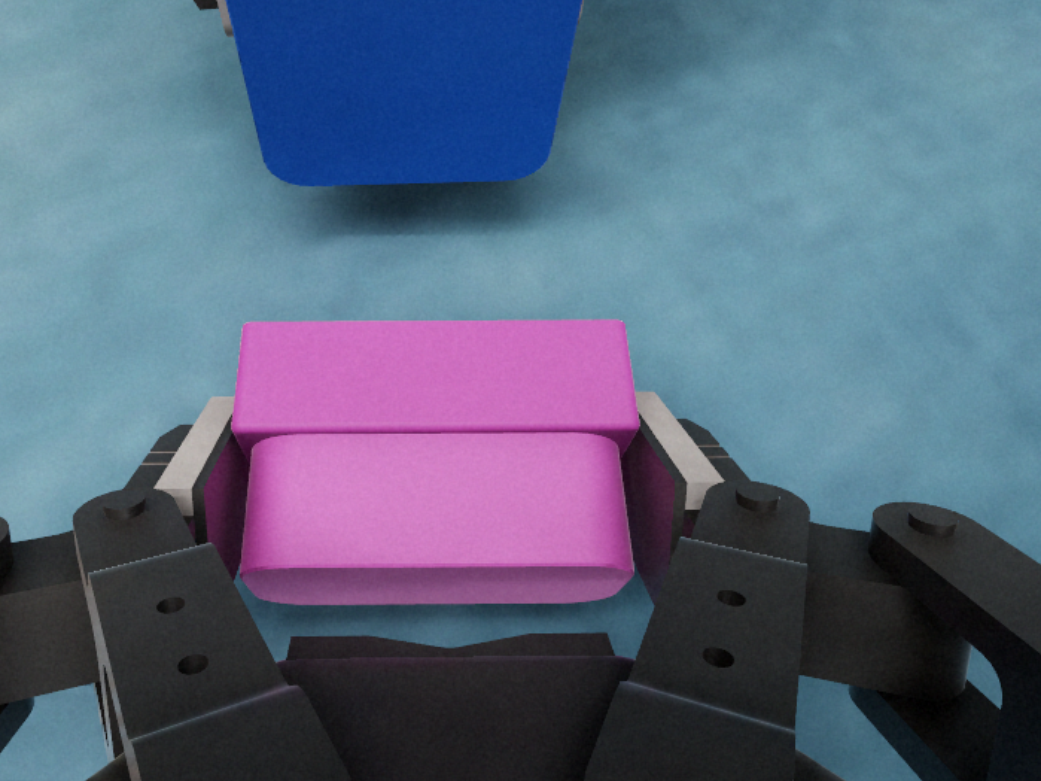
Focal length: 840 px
Input: Can the hand, opened 3 cm, get around the pink toy block at (505, 406)? Return JSON.
Output: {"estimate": false}
Input: Estimate depth: the pink toy block at (505, 406). Use cm. No need to be exact. Return JSON.
Output: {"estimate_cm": 13}
